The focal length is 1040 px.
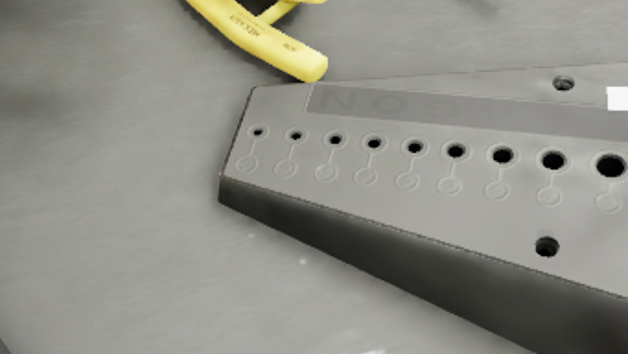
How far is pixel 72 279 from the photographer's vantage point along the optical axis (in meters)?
0.398

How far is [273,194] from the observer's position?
40.4 cm

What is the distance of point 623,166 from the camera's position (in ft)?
1.285

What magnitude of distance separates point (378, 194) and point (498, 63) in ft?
0.368

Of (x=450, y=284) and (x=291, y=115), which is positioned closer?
(x=450, y=284)

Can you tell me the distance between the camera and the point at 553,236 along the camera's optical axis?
375mm

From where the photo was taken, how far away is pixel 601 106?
40.9 centimetres

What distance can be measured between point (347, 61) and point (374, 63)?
0.012m

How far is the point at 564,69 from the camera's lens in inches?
16.68

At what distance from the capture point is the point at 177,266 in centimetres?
40.3

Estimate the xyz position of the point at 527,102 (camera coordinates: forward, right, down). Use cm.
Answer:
(41.5, 8.5, -3.0)

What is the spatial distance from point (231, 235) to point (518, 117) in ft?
0.402

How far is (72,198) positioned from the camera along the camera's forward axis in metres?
0.420

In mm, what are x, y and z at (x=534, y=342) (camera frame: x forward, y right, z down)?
(384, 81, 60)

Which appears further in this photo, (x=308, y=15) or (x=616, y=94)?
(x=308, y=15)

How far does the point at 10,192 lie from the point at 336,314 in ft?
0.463

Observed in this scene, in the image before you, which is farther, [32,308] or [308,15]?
[308,15]

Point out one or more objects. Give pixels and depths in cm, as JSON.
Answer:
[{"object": "black hex key stand", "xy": [507, 201], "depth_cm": 38.7}]
